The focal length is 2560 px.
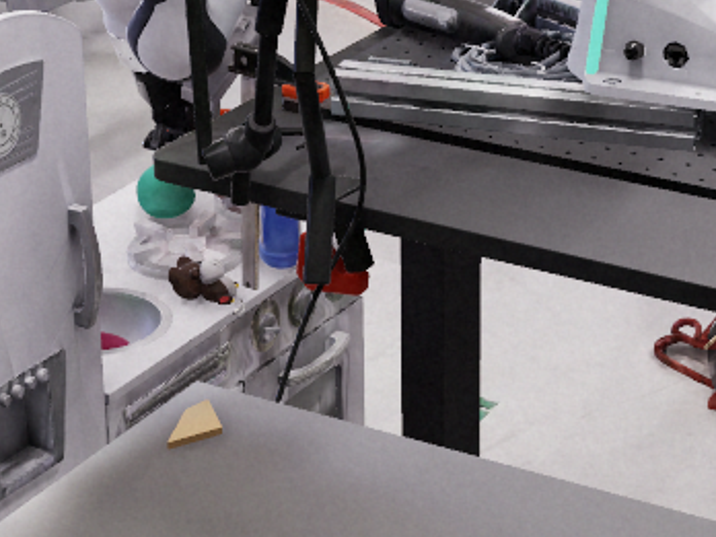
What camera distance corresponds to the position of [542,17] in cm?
252.7

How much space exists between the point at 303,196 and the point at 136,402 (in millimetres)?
466

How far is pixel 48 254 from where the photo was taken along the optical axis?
2.40 metres

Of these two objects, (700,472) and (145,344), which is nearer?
(145,344)

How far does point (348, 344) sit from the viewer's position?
2901 mm

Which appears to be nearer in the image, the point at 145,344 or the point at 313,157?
the point at 313,157

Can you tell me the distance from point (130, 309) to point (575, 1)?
601mm

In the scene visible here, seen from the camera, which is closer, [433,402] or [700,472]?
[433,402]

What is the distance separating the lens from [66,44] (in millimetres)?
2354

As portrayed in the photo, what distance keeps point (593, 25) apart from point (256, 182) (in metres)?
0.33

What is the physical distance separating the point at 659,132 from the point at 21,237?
591 millimetres

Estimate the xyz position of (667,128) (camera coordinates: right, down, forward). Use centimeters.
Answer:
(27.0, -12.2, 225.2)

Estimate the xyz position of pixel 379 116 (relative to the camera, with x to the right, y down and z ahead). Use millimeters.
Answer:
(19, -138, 2323)

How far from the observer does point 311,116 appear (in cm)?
211.4

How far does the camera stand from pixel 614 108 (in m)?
2.25

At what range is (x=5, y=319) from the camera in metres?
2.36

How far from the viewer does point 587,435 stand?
334.9 centimetres
